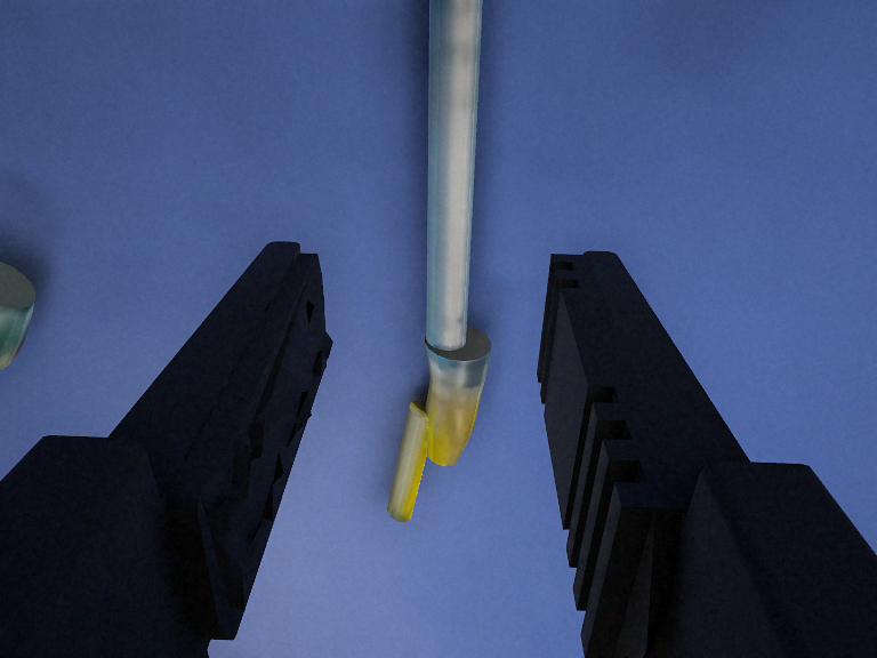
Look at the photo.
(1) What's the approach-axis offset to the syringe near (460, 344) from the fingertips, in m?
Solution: Roughly 0.021 m
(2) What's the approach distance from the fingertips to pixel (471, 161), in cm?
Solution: Roughly 2.1 cm
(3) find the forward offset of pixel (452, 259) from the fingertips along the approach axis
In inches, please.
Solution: Roughly 0.8 in
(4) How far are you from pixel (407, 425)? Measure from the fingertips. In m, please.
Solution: Roughly 0.044 m
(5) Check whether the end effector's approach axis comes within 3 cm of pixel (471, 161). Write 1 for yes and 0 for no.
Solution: 1
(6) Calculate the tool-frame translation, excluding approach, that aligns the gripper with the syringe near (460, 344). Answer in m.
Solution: Right 0.003 m, down 0.018 m
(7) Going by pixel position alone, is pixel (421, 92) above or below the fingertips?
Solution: Above
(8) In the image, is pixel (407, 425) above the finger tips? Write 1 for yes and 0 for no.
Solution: 0
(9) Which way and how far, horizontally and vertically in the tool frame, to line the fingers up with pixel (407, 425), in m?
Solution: Left 0.007 m, down 0.037 m
